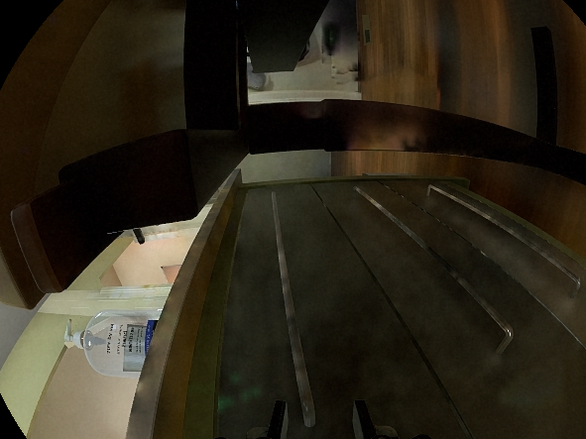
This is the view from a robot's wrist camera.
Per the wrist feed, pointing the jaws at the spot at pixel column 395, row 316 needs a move up.
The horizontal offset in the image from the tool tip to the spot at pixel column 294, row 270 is 30 mm to the left.
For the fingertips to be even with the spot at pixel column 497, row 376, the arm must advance 23 mm.
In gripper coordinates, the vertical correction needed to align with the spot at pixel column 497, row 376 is 16 mm down.
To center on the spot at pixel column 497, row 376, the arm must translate right.
